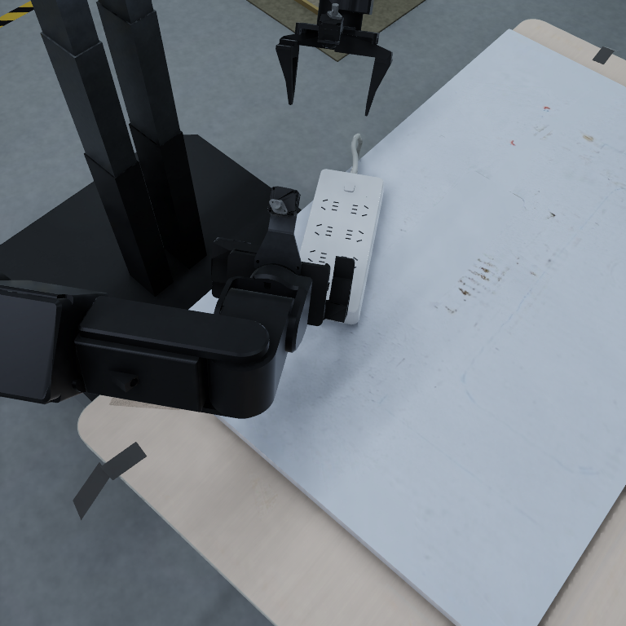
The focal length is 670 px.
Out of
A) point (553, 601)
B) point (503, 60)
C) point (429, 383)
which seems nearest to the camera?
point (553, 601)

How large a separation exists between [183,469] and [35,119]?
161.2 centimetres

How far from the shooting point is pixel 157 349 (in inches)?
20.61

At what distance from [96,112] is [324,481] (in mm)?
621

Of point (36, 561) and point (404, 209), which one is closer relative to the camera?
point (404, 209)

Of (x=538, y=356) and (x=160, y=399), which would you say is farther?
(x=538, y=356)

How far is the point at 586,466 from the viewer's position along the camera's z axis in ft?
2.333

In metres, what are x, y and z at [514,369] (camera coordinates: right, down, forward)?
(0.232, 0.065, 0.770)

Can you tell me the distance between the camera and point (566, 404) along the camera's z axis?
74.8 centimetres

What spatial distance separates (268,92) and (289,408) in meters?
1.537

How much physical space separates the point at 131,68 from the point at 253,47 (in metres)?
1.275

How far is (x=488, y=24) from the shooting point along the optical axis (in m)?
2.249

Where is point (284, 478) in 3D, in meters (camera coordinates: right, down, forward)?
(-0.031, 0.177, 0.717)

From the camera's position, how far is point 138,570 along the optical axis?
1.329 meters

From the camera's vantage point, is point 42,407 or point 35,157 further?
point 35,157

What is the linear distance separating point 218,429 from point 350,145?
1.369 m

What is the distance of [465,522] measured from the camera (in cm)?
67.8

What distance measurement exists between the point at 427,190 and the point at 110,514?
0.949m

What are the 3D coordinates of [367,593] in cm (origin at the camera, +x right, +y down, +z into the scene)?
(5.3, 27.7, 65.8)

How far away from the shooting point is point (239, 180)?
1532mm

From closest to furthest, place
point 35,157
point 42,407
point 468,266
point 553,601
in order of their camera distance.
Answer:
point 553,601
point 468,266
point 42,407
point 35,157

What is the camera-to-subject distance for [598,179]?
925 millimetres

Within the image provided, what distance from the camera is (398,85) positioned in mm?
2083
